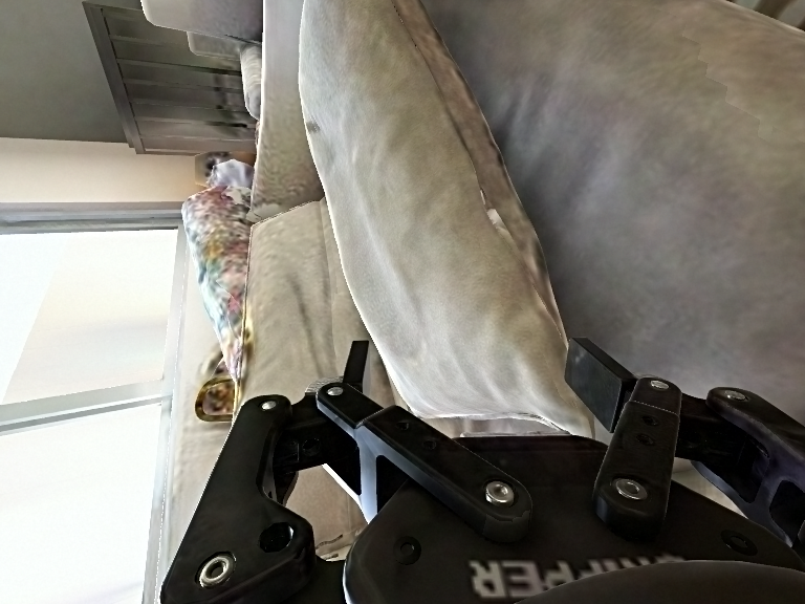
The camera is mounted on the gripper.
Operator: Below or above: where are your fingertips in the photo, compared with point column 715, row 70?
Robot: Below
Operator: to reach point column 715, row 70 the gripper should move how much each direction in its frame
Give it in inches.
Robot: 6.2 to the right, then 5.3 up, then 3.3 forward
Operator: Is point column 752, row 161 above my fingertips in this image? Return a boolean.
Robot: True
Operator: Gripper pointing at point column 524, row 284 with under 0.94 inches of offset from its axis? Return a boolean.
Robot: False
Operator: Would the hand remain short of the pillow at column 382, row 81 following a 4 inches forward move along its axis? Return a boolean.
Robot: True
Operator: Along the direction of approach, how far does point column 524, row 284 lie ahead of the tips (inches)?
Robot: 3.0
